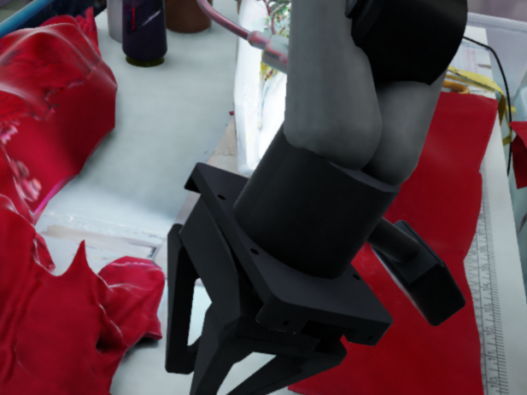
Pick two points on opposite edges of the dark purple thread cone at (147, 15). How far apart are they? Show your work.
True size ≈ 4.9 cm
Edges: (122, 15), (164, 15)
Size in the image = 164 - 122 = 42 px
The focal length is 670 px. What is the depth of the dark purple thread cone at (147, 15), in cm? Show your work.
Distance = focal length × true size / size in the image = 670 × 4.9 / 42 = 78.2 cm
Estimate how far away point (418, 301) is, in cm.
32.8
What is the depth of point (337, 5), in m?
0.252
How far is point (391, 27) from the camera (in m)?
0.253
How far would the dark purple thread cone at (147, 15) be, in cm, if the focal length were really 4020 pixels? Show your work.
Distance = focal length × true size / size in the image = 4020 × 4.9 / 42 = 469.0 cm
